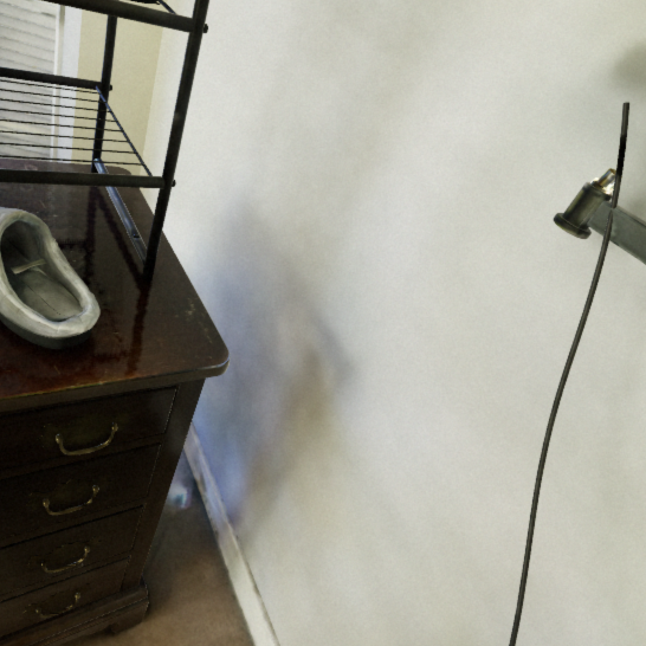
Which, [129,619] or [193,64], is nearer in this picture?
[193,64]

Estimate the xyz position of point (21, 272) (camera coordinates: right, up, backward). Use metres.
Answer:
(-0.343, 0.057, -0.564)

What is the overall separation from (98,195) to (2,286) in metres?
0.33

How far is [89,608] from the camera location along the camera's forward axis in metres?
0.94

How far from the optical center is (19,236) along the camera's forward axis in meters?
0.60

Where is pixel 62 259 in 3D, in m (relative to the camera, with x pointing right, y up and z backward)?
(-0.300, 0.073, -0.571)

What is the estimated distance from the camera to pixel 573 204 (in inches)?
16.63

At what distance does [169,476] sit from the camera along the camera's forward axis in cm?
76.7

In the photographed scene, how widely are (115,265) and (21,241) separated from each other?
0.376ft

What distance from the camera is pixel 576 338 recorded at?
0.41m

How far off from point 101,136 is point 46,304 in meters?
0.38

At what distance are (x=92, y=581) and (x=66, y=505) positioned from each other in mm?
286

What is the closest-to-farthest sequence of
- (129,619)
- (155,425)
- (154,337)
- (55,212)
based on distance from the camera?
1. (154,337)
2. (155,425)
3. (55,212)
4. (129,619)

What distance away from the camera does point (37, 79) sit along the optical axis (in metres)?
0.69

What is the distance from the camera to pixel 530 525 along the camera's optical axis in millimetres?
431

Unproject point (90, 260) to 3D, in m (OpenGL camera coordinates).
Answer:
(-0.310, 0.083, -0.663)

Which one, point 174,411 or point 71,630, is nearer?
point 174,411

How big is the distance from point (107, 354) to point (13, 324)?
9.8cm

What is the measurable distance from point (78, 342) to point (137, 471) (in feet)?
0.83

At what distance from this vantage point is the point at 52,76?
2.298 ft

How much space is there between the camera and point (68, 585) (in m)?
0.84

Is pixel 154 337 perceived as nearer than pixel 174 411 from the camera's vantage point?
Yes

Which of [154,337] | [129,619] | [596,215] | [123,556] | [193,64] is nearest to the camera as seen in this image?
[596,215]
